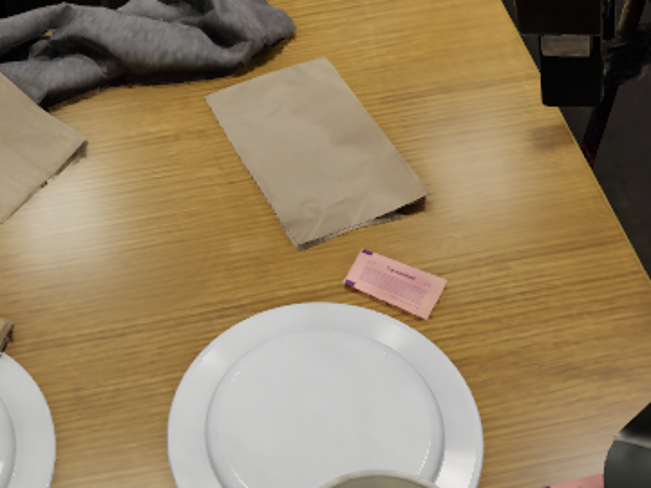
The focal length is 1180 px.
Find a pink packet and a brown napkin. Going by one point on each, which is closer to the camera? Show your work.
Pink packet: at (389, 286), depth ≈ 77.3 cm
Brown napkin: at (313, 134), depth ≈ 86.6 cm
Depths: 77.3 < 86.6
Answer: pink packet
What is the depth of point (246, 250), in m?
0.801
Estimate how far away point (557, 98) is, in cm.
43.5
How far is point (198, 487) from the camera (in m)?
0.687
